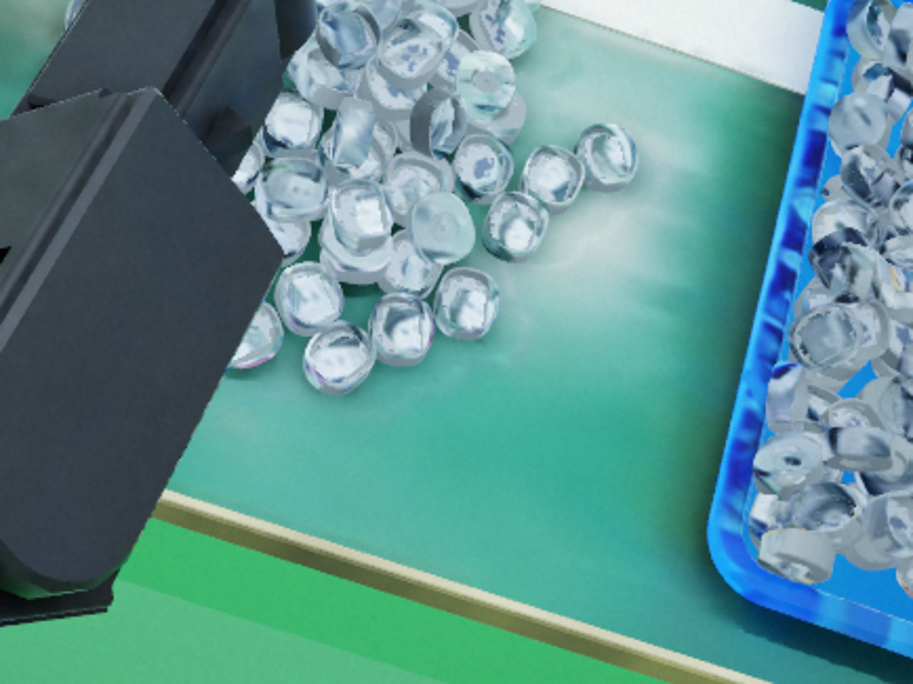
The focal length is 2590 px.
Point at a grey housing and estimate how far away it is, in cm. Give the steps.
Location: (489, 179)
Edges: (454, 155), (508, 183)
Apparent size = √((508 − 454)² + (183 − 155)²) = 61 px
Actual size ≈ 2.7 cm
Depth = focal length × actual size / apparent size = 2590 × 2.7 / 61 = 114.6 cm
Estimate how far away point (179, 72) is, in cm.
87.5
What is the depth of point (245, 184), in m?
1.131
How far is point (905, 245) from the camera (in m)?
1.127
